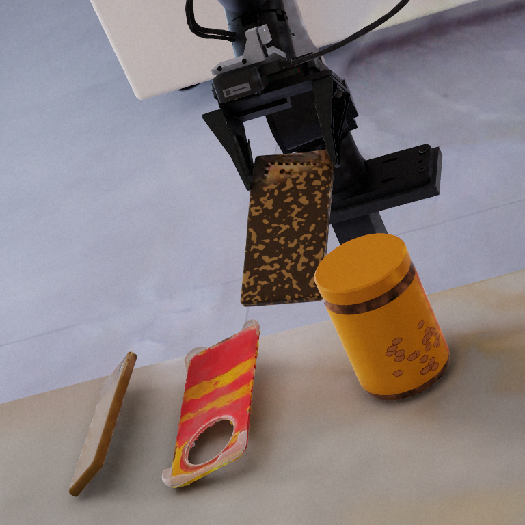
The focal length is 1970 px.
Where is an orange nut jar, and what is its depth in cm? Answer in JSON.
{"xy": [414, 344], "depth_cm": 153.2}
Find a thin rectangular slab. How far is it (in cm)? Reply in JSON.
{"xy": [95, 445], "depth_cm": 160.4}
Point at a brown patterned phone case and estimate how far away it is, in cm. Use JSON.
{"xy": [286, 202], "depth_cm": 182.9}
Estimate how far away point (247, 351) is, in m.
1.637
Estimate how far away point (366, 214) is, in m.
2.059
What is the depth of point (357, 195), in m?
2.054
